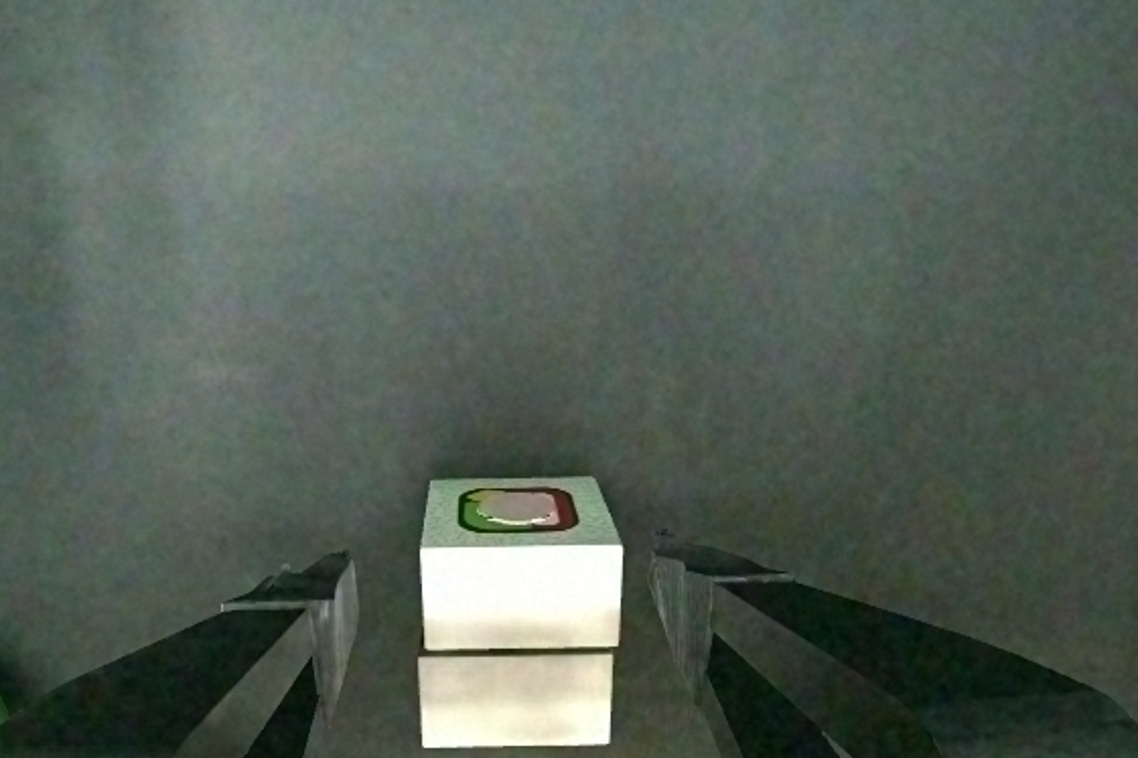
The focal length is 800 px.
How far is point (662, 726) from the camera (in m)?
0.20
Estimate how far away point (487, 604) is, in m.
0.15
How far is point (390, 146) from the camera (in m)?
0.15
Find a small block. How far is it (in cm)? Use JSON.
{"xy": [483, 584], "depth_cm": 14.4}
